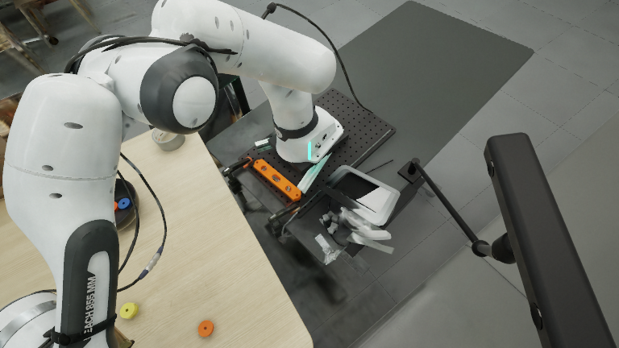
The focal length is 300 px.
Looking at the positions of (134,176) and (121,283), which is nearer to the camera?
(121,283)

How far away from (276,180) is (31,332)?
2.052 feet

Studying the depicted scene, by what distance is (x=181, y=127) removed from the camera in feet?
1.267

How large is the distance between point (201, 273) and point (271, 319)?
22.4 cm

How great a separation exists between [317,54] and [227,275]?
59.1 centimetres

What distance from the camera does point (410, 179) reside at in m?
0.911

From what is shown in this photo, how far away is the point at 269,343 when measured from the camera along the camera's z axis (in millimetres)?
703

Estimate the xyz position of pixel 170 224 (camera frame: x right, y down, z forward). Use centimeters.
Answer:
(-40.9, 14.8, 88.0)

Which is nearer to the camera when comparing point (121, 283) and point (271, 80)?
point (271, 80)

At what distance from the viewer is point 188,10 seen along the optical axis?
0.406m

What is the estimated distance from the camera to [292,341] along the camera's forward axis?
27.67 inches

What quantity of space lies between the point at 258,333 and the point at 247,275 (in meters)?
0.141

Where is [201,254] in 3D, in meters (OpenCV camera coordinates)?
(-0.297, 0.221, 0.827)

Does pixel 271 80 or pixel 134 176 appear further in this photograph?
pixel 134 176

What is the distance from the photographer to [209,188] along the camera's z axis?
3.073ft

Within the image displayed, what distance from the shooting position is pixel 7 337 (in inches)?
15.04

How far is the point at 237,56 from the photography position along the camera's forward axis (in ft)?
1.600
